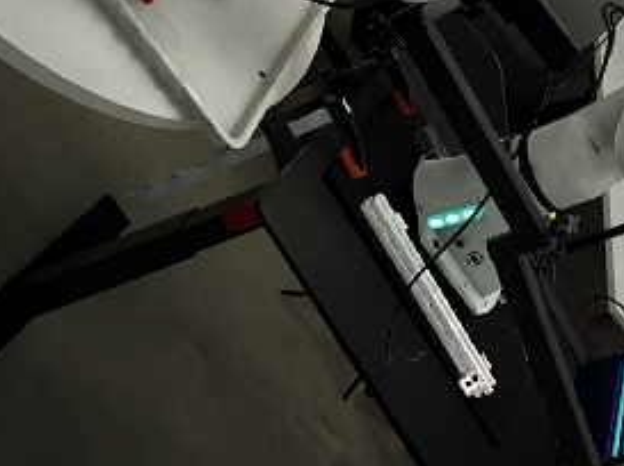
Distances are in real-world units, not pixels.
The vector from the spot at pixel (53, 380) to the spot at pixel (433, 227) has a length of 0.9 meters.
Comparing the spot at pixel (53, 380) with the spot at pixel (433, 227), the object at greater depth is the spot at pixel (53, 380).
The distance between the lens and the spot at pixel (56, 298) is 1.8 meters.
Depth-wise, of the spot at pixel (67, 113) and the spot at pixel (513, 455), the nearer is the spot at pixel (513, 455).
